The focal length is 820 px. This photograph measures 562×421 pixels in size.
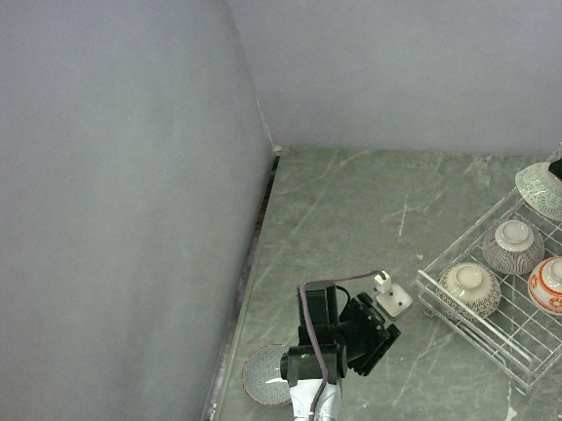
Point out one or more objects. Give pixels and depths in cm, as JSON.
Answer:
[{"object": "green patterned bowl", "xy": [540, 195], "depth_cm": 138.1}, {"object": "striped bowl", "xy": [504, 252], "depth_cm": 148.6}, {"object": "white wire dish rack", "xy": [544, 362], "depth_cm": 132.7}]

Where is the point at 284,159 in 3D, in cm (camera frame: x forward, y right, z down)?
(182.8, 0.8, -11.4)

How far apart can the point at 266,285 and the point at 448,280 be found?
1.215ft

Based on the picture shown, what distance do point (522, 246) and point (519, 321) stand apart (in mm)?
140

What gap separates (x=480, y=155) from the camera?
1.74 m

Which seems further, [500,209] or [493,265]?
[500,209]

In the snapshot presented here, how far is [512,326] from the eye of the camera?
1.49 metres

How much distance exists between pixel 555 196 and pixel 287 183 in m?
0.61

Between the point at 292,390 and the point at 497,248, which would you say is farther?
the point at 497,248

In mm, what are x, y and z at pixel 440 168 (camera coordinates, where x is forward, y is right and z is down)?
(1737, 338, -90)

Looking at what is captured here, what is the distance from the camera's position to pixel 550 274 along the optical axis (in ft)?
4.67

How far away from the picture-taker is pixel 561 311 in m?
1.43

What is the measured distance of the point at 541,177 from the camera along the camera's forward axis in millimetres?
1386

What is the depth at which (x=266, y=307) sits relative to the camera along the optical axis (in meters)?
1.61

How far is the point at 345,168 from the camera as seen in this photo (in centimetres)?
178.2

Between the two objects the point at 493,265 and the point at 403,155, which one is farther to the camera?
the point at 403,155

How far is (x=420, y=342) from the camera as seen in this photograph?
1.51 metres

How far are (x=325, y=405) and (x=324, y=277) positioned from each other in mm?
589
